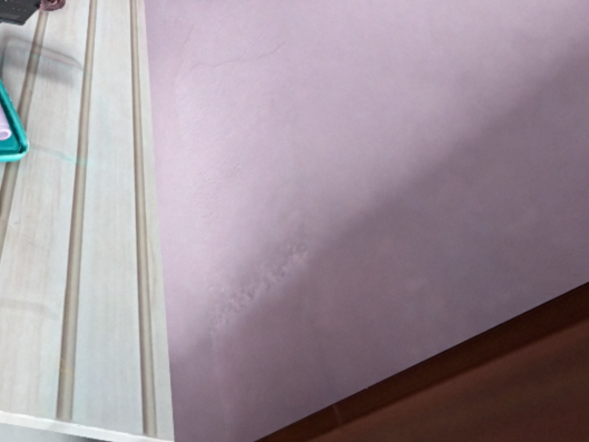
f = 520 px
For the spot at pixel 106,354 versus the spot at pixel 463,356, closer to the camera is the spot at pixel 106,354.
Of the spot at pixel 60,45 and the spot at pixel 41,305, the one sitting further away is the spot at pixel 60,45.
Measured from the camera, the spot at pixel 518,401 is 0.463 m away.
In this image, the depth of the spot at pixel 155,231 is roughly 0.418 m.
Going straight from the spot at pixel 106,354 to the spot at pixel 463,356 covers 0.299 m.
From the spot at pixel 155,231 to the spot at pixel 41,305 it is 0.132 m.
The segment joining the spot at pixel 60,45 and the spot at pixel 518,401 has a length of 0.500 m.
